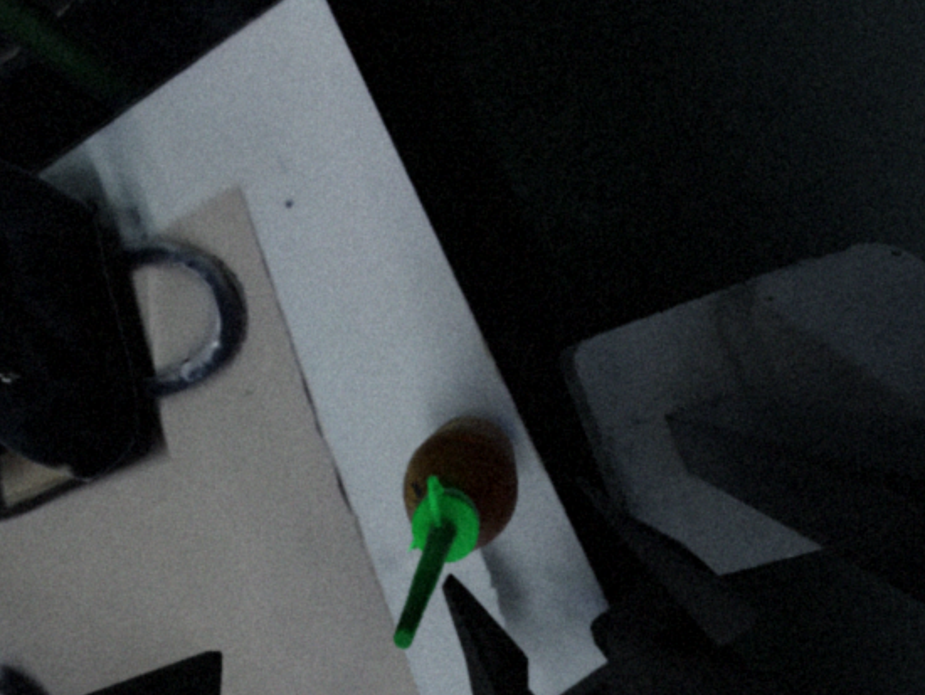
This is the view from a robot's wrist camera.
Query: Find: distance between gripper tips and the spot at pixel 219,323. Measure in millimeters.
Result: 271 mm
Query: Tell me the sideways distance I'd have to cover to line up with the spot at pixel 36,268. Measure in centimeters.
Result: left: 26.2 cm
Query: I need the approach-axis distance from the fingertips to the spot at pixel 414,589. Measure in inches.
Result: 1.0 in
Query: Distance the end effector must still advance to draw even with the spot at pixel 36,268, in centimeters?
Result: 15.6 cm
